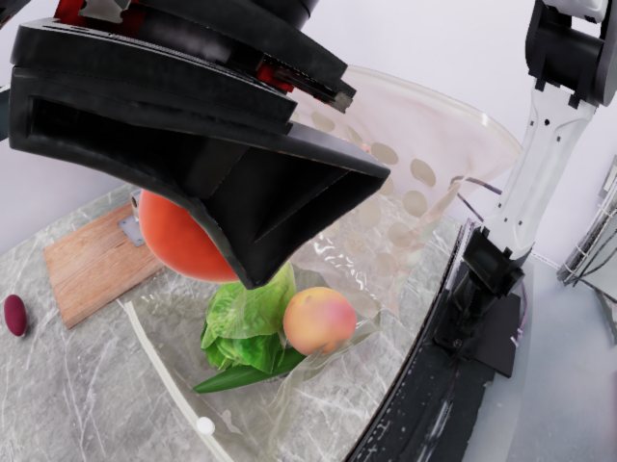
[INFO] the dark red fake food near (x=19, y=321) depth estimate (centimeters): 24
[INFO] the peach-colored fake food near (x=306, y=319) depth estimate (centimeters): 26
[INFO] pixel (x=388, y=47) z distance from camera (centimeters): 53
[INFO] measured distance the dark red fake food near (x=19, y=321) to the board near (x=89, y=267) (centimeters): 16
